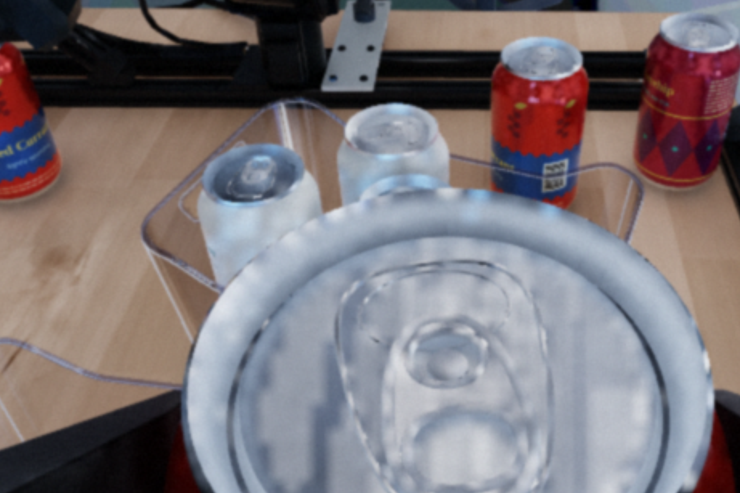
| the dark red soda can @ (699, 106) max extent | 0.130 m |
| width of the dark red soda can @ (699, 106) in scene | 0.064 m |
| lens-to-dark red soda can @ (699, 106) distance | 0.563 m |
